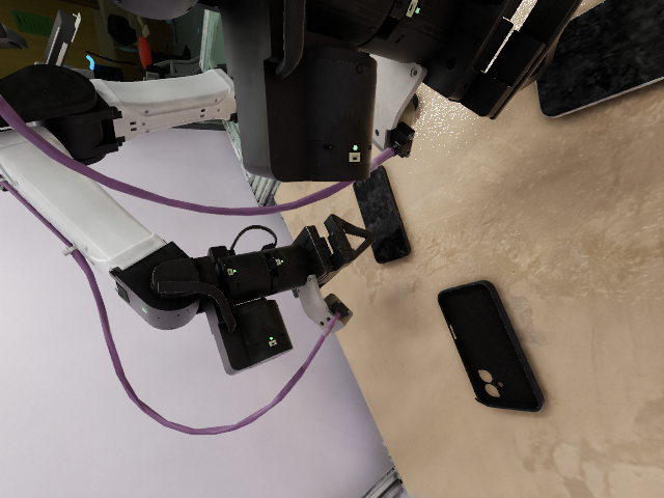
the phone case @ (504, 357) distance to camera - 33.7 cm
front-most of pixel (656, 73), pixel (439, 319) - Pixel (656, 73)
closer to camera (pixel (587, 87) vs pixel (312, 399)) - Pixel (587, 87)
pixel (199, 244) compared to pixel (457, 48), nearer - Pixel (457, 48)
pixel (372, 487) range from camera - 57.8 cm
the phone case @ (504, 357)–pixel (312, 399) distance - 42.7 cm
